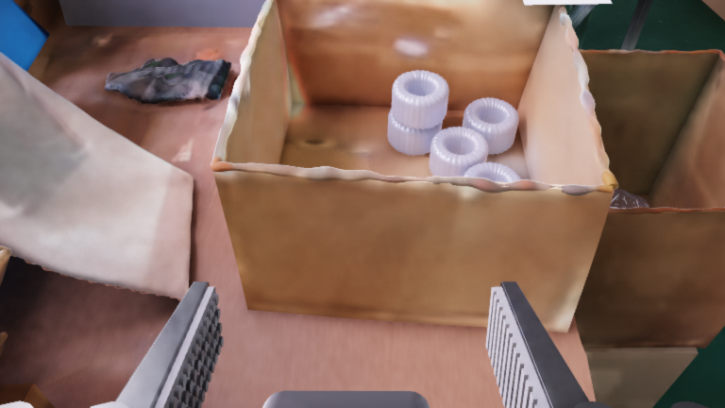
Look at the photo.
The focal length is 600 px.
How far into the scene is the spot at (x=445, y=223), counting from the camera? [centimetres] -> Roughly 47.6 centimetres from the viewpoint.
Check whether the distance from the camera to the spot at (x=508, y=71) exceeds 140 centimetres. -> no
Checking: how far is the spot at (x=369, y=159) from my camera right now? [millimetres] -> Close to 725 millimetres.
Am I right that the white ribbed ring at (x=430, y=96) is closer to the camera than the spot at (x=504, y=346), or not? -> no
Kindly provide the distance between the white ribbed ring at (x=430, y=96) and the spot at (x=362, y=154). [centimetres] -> 11.3 centimetres or so.
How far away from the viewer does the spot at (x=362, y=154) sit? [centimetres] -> 73.0 centimetres, roughly.
